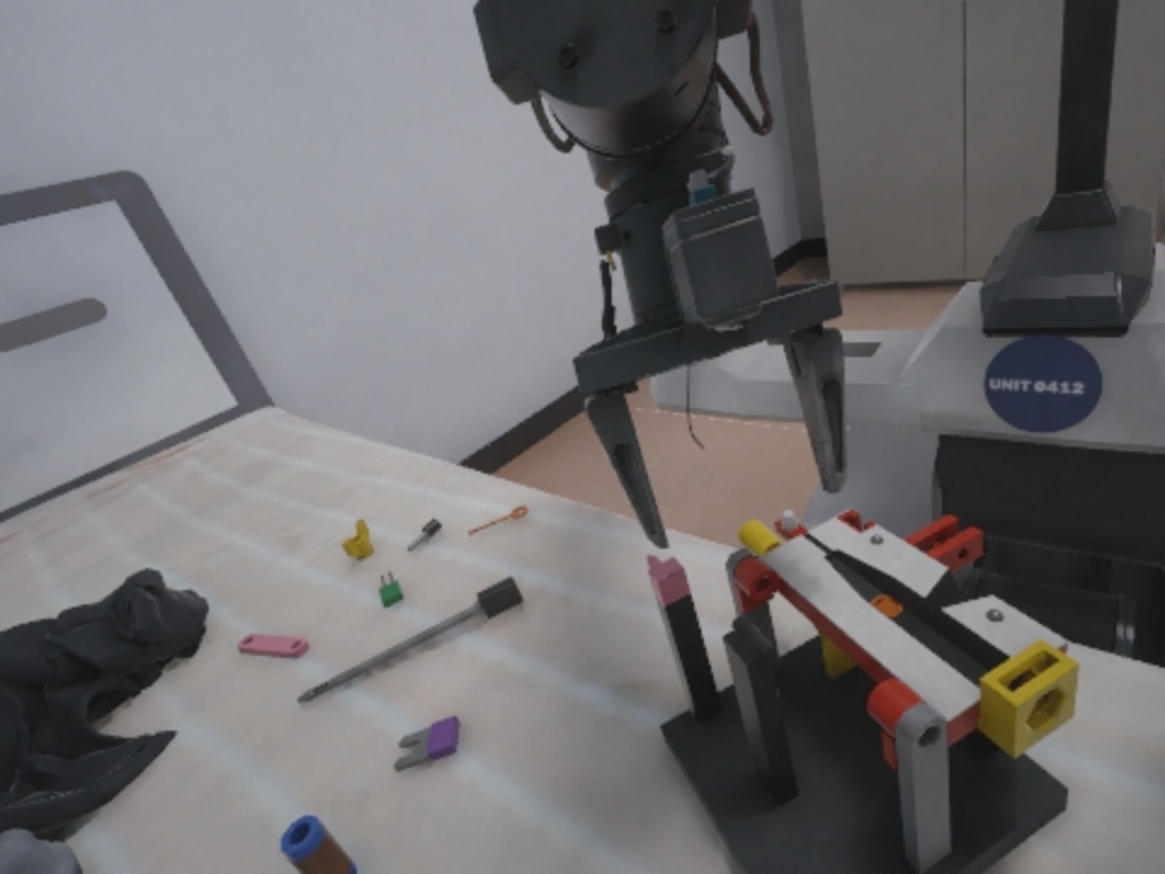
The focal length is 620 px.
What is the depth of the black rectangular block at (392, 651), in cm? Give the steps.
Physical size ≈ 18.8 cm
Edge pixels: (296, 699), (519, 588)
Apparent size = sqrt((519 - 296)^2 + (699 - 588)^2) = 249 px
Depth = focal length * physical size / apparent size = 620 * 18.8 / 249 = 46.8 cm
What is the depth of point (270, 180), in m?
1.231
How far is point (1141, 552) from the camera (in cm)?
51.6
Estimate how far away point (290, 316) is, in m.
1.289
